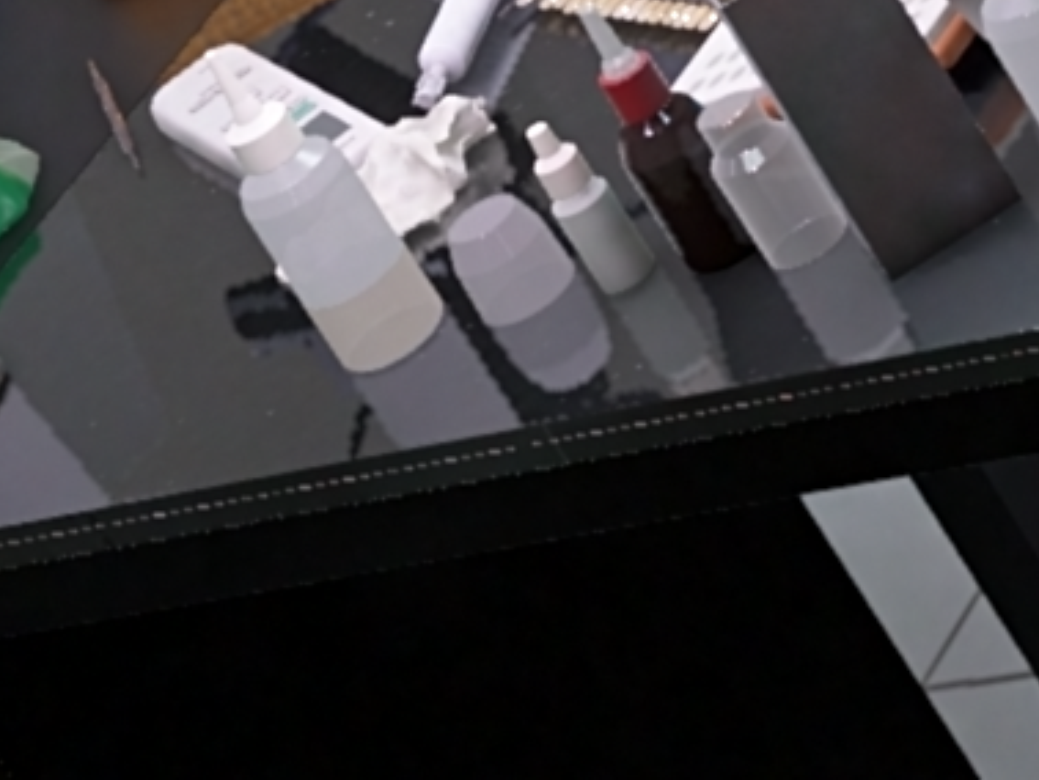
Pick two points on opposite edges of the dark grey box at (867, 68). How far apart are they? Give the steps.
Actual span ≈ 5.3 cm
Opposite edges: (786, 120), (923, 34)
Apparent span = √((923 - 786)² + (120 - 34)²) = 162 px
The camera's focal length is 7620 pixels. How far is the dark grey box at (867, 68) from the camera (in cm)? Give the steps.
Depth = focal length · actual span / apparent span = 7620 · 5.3 / 162 = 249.3 cm
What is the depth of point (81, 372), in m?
2.817
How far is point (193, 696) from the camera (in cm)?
291.1
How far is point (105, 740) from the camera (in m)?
2.871
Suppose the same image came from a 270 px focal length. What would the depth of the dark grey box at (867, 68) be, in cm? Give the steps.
Depth = focal length · actual span / apparent span = 270 · 5.3 / 162 = 8.8 cm
